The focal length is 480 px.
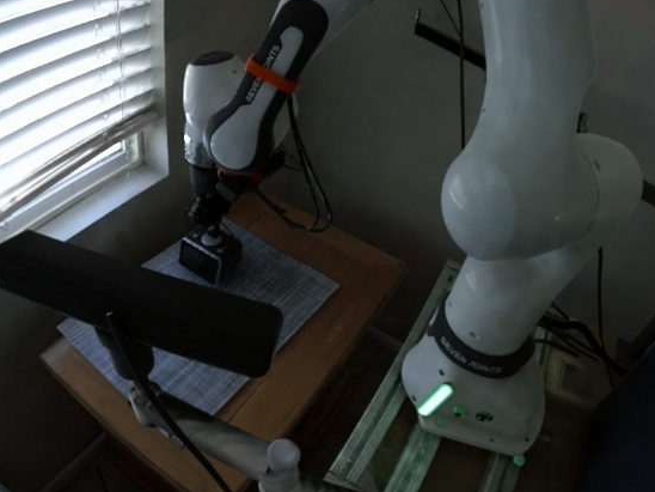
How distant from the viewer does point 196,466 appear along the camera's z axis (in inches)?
25.08

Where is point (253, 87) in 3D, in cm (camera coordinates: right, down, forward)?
(-8.9, -19.2, 55.2)

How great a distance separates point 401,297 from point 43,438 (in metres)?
1.101

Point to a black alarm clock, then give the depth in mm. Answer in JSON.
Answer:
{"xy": [209, 260], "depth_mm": 872}

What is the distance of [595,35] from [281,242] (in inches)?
31.59

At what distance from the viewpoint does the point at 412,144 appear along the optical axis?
1.171 metres

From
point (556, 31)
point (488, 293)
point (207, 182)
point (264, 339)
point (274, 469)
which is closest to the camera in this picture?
point (264, 339)

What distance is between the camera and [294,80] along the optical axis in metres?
0.546

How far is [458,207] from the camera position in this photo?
0.376m

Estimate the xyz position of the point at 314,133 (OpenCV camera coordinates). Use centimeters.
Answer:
(-3.4, -31.7, 131.5)

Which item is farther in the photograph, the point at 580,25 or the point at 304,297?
the point at 304,297

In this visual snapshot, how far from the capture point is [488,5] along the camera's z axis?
380 mm

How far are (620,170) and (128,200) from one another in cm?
83.3

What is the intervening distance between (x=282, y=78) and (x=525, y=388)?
0.488 meters

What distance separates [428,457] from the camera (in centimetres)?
56.5

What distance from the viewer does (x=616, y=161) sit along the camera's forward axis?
400 millimetres

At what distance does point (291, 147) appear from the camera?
1.387 meters

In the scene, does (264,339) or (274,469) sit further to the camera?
(274,469)
